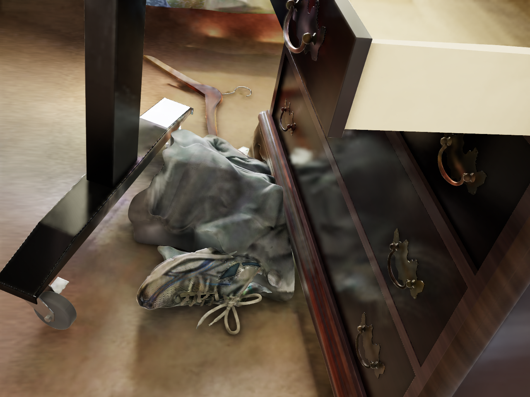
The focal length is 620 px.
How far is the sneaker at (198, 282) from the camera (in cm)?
114.3
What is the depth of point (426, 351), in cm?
72.8
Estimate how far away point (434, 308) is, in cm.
71.2
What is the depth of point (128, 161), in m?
1.195
